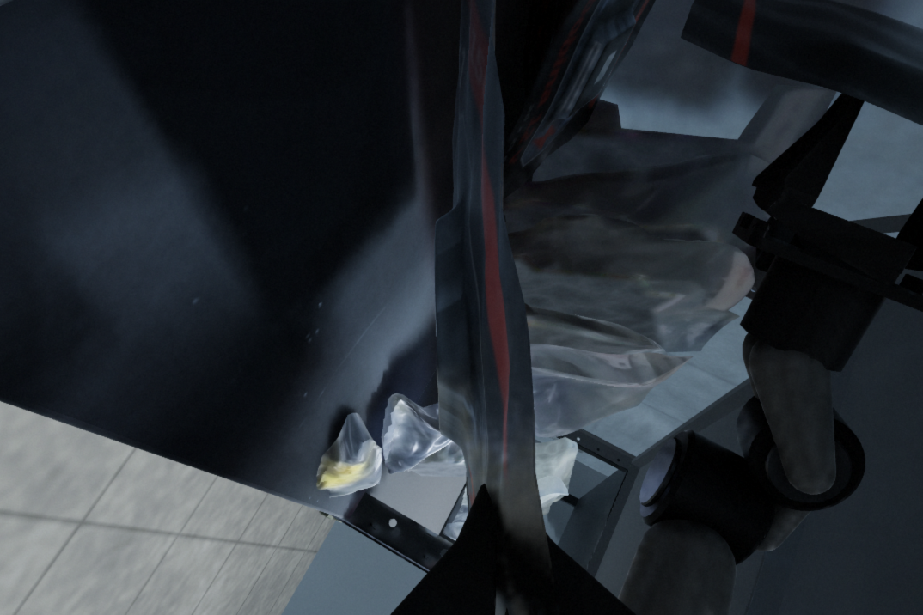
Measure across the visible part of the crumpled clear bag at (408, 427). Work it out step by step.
True size ~ 6.1 cm
Edge pixels: (396, 393), (421, 460)
Apparent size = sqrt((421 - 396)**2 + (460 - 393)**2) = 72 px
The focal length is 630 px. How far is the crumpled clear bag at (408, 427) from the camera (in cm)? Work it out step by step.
Distance from the camera = focal length * true size / apparent size = 630 * 6.1 / 72 = 53.4 cm
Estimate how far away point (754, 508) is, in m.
0.349
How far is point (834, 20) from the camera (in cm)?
30.9
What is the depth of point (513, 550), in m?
0.105
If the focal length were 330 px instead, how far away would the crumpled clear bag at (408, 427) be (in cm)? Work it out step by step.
Distance from the camera = focal length * true size / apparent size = 330 * 6.1 / 72 = 28.0 cm
